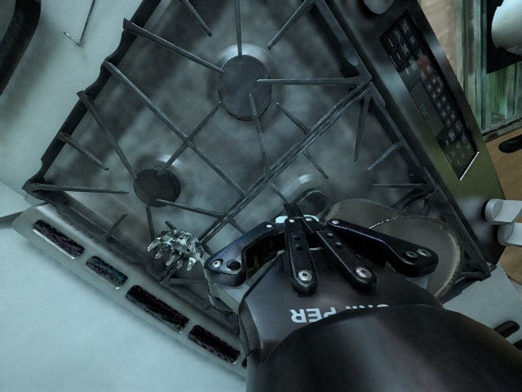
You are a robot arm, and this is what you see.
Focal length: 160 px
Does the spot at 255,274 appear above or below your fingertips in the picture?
below
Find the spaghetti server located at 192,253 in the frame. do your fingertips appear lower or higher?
higher
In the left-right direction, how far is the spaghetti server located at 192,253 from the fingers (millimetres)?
left 156 millimetres
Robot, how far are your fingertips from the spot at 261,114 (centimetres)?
20.8 centimetres
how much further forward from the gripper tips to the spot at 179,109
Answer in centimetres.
18.5 centimetres
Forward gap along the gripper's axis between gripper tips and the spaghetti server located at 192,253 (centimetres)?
9.3 centimetres
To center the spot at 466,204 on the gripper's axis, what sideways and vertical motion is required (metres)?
right 0.367 metres; down 0.045 metres
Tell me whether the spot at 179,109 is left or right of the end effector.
left
